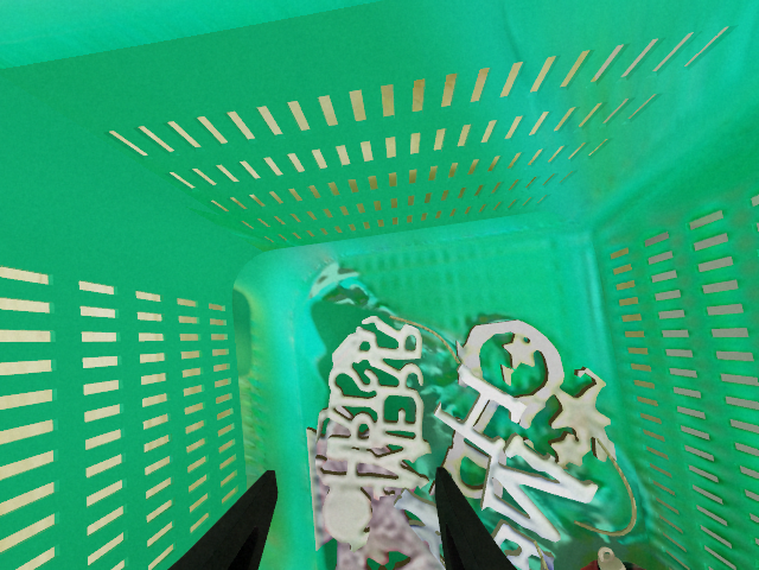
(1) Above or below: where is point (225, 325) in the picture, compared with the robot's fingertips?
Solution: Point (225, 325) appears above the robot's fingertips in the picture.
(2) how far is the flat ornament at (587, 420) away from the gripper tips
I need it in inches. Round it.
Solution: About 5 inches.
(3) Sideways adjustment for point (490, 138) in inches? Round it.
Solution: Around 2 inches to the right.
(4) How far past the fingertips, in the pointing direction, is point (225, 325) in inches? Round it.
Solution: About 2 inches, forward only.
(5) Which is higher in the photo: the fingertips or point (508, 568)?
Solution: In the photo, the fingertips appear higher than point (508, 568).
